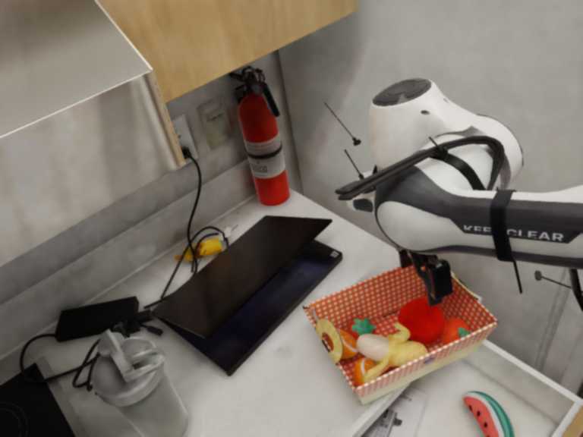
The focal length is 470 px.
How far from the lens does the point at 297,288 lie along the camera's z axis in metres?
0.95

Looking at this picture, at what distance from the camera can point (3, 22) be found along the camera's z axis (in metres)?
0.29

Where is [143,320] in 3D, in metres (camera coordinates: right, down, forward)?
(-0.304, 0.209, 0.955)

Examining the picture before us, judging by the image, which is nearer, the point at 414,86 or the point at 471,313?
the point at 414,86

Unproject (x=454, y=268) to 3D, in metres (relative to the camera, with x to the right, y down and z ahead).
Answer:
(0.360, 0.111, 1.031)

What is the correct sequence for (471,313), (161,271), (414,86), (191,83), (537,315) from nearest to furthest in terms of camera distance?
(414,86) < (191,83) < (471,313) < (537,315) < (161,271)

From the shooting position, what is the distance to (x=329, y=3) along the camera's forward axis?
69.7 centimetres

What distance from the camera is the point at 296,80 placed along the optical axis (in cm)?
109.0

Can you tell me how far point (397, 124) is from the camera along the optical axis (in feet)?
1.72

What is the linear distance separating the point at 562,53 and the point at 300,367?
63.6cm

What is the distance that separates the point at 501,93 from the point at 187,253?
2.339ft

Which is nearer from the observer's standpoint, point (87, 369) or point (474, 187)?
point (474, 187)

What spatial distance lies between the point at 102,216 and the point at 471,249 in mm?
795

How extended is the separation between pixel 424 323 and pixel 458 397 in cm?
25.1

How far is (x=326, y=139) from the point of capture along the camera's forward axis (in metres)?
1.13

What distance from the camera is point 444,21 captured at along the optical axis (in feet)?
2.39

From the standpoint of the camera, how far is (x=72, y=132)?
0.29m
